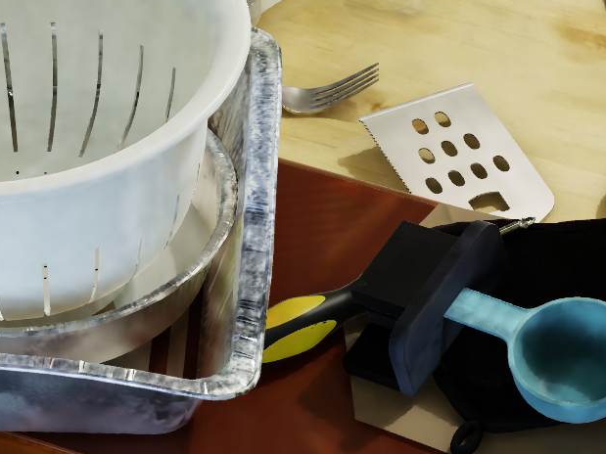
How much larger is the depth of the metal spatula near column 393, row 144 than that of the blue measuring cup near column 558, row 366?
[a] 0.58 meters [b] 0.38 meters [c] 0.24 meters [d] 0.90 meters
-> [b] 0.38 meters
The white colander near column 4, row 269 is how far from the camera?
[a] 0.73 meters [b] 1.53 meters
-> [b] 1.53 meters
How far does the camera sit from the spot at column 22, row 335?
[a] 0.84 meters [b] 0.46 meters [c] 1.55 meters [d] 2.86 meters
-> [c] 1.55 meters
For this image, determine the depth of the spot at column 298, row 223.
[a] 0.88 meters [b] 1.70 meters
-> [b] 1.70 meters
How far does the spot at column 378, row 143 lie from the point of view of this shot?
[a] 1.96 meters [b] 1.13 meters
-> [a] 1.96 meters
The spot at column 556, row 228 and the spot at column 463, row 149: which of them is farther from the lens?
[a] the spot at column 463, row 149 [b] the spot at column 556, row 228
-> [a] the spot at column 463, row 149
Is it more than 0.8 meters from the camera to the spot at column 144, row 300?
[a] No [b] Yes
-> [b] Yes
